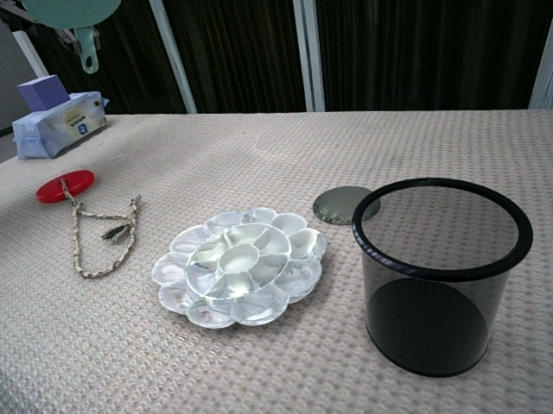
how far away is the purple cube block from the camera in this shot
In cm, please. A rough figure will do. 79
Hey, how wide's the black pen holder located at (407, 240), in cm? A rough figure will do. 8
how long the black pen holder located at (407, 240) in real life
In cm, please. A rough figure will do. 13
